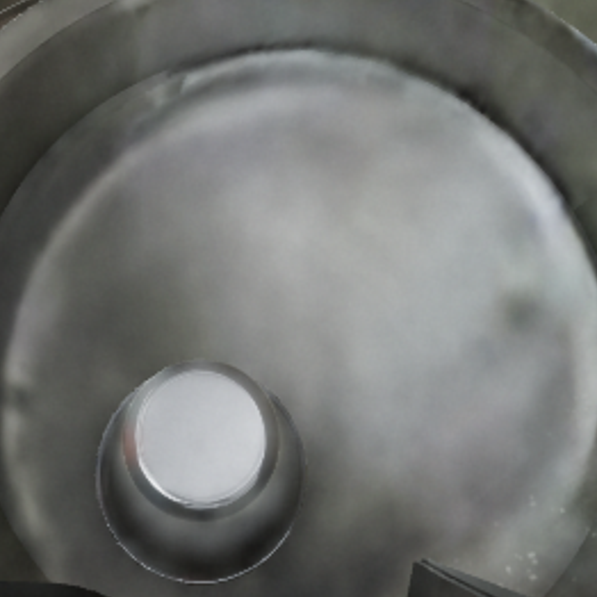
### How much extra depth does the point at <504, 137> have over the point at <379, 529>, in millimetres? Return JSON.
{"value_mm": 44}

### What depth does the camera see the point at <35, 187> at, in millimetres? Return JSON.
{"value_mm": 290}

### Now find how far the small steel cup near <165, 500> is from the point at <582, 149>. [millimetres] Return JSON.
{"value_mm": 186}

